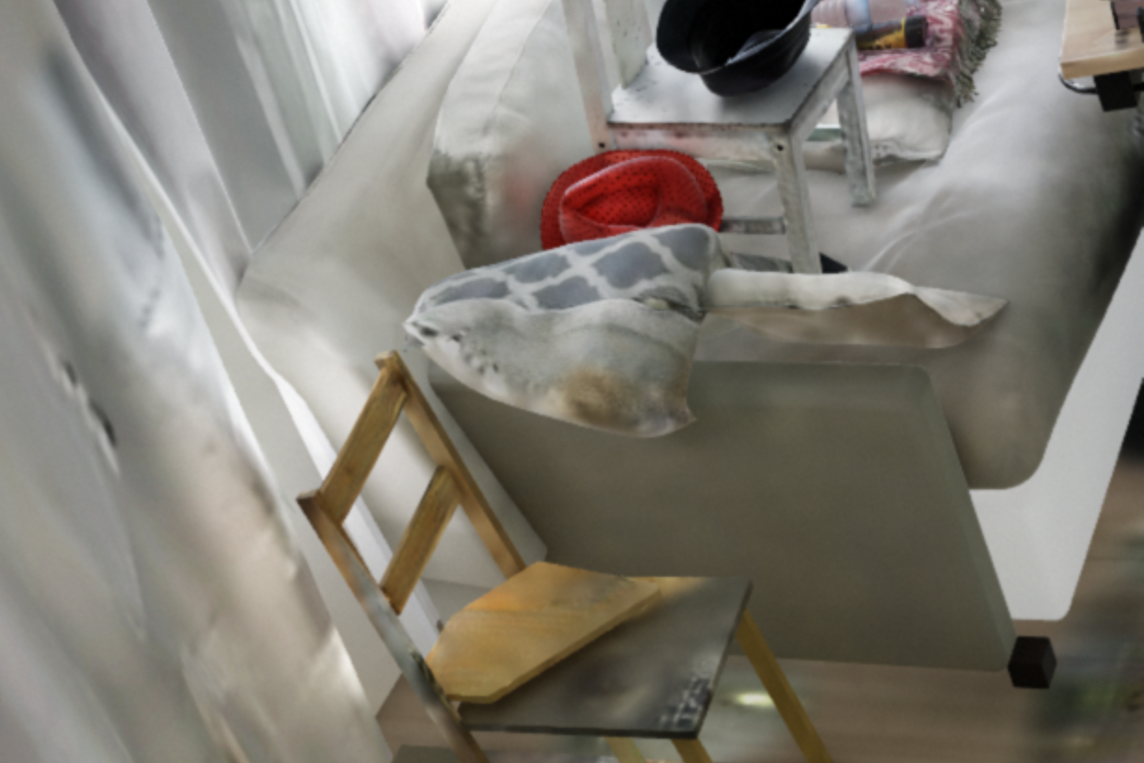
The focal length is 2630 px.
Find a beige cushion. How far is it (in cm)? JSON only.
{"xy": [893, 302], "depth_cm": 311.2}
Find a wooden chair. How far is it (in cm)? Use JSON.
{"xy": [495, 669], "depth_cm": 335.7}
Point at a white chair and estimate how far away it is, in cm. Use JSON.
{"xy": [782, 125], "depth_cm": 341.0}
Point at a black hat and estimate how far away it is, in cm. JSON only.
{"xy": [720, 8], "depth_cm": 355.6}
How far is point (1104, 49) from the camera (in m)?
3.168
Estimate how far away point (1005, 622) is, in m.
3.495
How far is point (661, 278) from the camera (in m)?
3.264
